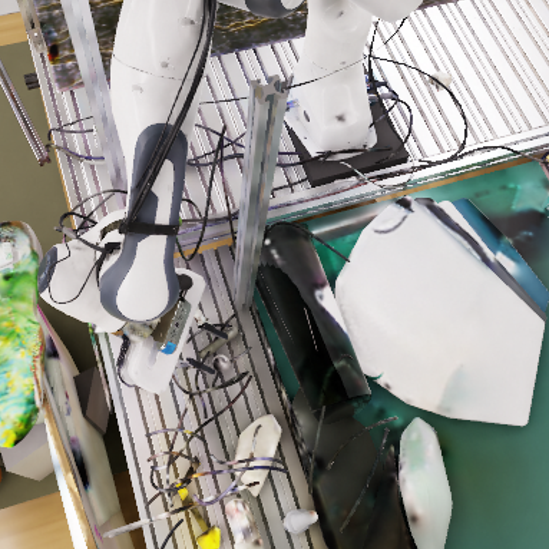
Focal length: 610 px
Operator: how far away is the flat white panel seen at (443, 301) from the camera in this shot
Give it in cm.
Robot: 114.1
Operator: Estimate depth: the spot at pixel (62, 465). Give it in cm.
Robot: 113.3
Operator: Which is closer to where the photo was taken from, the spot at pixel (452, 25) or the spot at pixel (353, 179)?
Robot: spot at pixel (353, 179)
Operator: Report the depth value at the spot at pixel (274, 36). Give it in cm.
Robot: 133.5
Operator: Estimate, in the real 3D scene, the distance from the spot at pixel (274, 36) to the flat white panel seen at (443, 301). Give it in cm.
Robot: 67.6
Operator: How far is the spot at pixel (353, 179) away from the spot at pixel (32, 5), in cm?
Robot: 73.1
